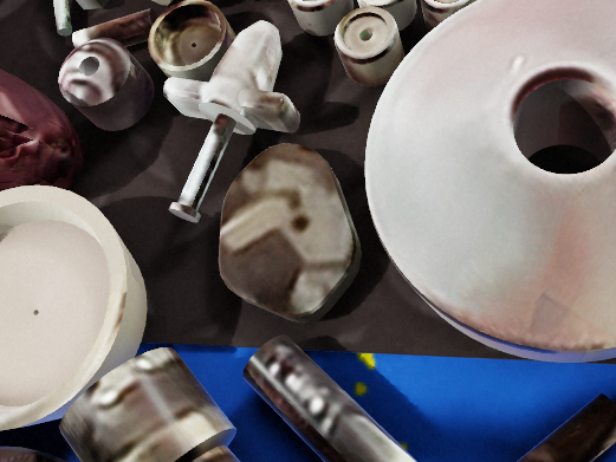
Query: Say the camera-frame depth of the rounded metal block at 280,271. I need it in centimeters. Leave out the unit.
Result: 23.0
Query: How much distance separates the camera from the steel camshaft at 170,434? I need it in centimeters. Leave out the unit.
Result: 19.6
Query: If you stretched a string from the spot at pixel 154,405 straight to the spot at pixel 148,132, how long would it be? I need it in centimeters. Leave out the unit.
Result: 11.0
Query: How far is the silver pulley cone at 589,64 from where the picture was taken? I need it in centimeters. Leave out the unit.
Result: 19.4
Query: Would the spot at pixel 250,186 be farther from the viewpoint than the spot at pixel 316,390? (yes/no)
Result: yes
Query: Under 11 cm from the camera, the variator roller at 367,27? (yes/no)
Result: no
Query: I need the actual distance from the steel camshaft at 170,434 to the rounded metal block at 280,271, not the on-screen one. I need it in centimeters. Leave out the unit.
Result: 5.9
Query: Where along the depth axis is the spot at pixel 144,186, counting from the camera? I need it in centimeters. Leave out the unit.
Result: 26.6
